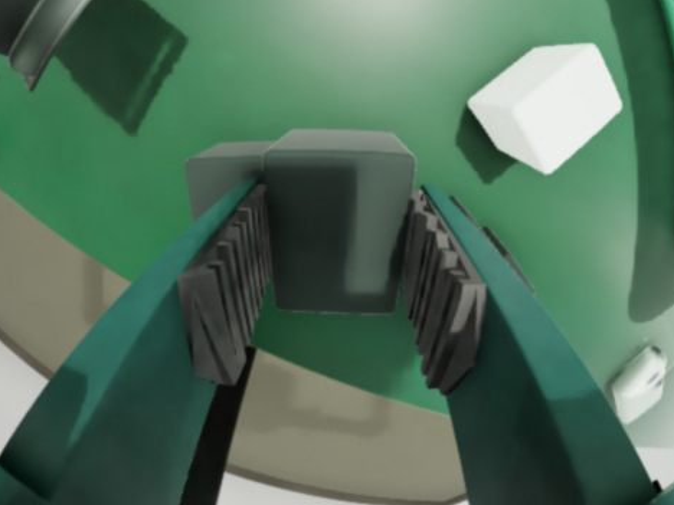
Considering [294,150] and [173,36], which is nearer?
[294,150]

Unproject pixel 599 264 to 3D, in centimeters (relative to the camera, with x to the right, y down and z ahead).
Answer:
(18.0, 0.8, 16.2)

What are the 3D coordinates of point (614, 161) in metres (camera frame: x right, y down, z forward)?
(0.163, -0.053, 0.128)

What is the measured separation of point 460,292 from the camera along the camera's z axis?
0.039 meters

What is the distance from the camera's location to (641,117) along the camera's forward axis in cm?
11.1

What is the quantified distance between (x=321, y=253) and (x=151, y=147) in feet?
0.395

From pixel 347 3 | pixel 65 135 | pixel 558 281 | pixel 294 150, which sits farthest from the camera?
pixel 558 281

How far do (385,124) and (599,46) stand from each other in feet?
0.430

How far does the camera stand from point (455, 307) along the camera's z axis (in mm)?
41

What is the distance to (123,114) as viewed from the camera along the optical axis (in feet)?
0.412

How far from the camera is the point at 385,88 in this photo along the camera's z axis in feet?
0.400

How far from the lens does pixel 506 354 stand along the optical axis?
0.102ft

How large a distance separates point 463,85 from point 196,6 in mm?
127

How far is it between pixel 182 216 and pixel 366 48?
12.4cm

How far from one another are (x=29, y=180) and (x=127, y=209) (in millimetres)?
99

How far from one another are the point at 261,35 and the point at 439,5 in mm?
79

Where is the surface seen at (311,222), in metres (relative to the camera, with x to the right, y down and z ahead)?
(-0.006, -0.007, 0.074)

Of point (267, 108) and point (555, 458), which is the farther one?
point (267, 108)

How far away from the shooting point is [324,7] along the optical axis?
10.4cm

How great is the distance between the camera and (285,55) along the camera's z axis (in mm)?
115

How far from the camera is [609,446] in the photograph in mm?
16

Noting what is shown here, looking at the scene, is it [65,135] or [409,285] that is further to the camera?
[65,135]

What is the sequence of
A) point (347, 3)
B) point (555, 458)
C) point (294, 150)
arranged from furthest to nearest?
point (347, 3) > point (294, 150) > point (555, 458)
